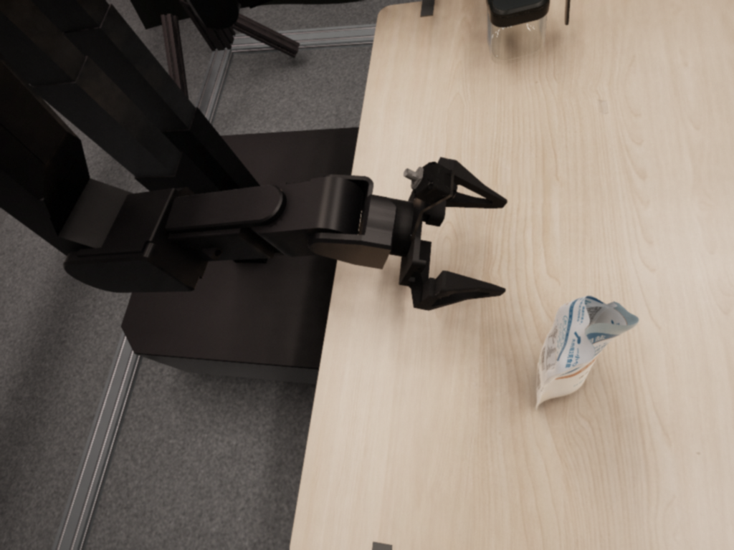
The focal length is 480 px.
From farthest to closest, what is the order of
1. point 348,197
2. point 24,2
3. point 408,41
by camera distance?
1. point 408,41
2. point 24,2
3. point 348,197

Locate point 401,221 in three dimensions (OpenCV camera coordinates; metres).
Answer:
(0.034, -0.052, 0.460)

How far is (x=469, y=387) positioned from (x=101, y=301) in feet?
4.42

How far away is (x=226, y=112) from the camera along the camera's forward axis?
5.482 feet

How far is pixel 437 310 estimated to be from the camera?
0.56m

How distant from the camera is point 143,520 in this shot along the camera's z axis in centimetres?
118.6

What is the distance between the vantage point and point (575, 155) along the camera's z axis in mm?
590

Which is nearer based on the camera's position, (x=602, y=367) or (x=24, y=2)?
(x=602, y=367)

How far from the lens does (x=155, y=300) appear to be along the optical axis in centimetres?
112.9

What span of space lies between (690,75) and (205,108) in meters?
1.49

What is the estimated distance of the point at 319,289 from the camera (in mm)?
1033

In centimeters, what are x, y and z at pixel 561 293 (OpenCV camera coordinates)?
(21.6, 2.0, 53.0)

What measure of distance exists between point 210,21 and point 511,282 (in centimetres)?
66.7

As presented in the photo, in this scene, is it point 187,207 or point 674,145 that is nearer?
point 187,207

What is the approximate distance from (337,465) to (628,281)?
1.228ft

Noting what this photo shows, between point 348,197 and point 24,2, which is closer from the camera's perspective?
point 348,197

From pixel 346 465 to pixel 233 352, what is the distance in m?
0.58

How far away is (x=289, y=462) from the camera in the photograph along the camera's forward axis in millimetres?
1153

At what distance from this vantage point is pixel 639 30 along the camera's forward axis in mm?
639

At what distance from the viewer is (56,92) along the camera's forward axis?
62.1 centimetres

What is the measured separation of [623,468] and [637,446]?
0.084 feet

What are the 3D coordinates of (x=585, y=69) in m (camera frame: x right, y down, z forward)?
(0.291, -0.275, 0.636)

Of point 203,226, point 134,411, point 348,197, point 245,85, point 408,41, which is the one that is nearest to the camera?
point 348,197
